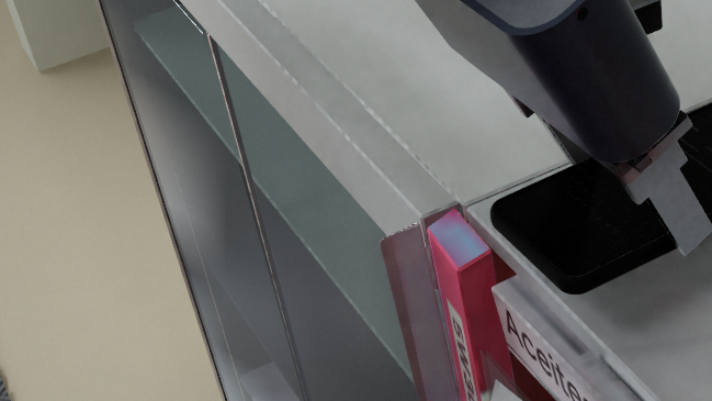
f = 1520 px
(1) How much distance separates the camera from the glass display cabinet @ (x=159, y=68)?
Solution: 140 cm
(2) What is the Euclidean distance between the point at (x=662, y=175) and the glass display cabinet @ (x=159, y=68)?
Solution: 81 cm
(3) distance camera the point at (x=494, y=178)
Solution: 85 cm
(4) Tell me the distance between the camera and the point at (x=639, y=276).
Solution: 75 cm
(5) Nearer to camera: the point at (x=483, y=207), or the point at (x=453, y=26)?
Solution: The point at (x=453, y=26)
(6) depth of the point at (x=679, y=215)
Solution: 68 cm
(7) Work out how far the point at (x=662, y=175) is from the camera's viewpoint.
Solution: 66 cm
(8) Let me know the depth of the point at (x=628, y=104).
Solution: 59 cm
